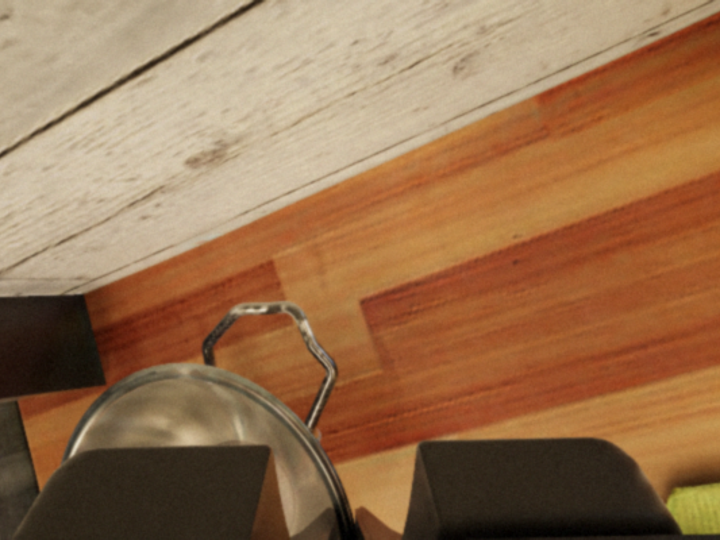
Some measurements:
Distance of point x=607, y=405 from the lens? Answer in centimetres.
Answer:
It's 18.7 centimetres away.
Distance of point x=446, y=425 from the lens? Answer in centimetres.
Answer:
20.4 centimetres from the camera.
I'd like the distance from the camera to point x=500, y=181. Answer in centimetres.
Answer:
Maybe 19.9 centimetres.
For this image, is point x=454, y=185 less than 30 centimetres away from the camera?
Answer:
Yes.
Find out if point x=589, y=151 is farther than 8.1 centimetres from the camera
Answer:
Yes.
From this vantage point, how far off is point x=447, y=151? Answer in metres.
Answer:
Looks like 0.205 metres.
